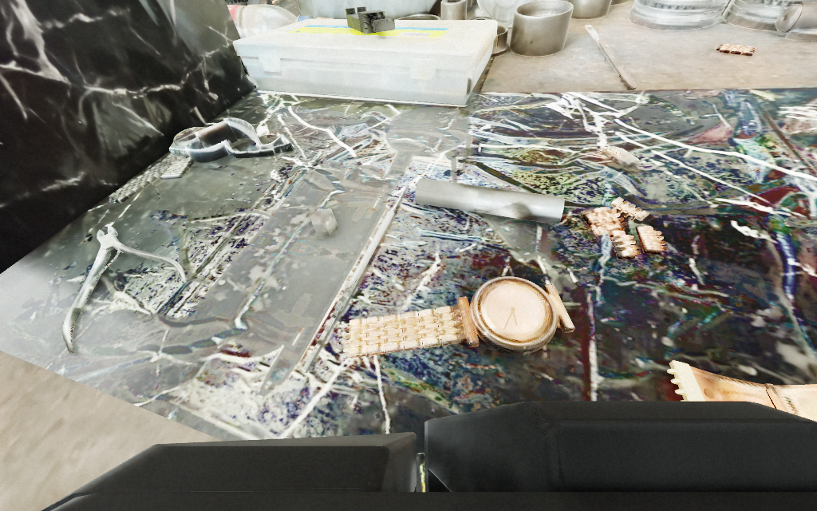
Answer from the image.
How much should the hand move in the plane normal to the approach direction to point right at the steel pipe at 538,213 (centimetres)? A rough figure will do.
right 8 / up 9
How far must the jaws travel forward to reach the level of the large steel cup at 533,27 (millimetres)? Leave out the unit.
218
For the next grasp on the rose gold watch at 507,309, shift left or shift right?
right
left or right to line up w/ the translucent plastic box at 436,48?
right
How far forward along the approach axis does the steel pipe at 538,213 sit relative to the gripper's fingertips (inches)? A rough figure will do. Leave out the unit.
4
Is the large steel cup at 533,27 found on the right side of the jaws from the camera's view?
Yes.
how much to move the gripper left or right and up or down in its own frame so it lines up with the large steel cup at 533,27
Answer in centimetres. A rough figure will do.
right 14 / up 35
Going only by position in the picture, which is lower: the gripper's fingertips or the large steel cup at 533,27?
The gripper's fingertips.
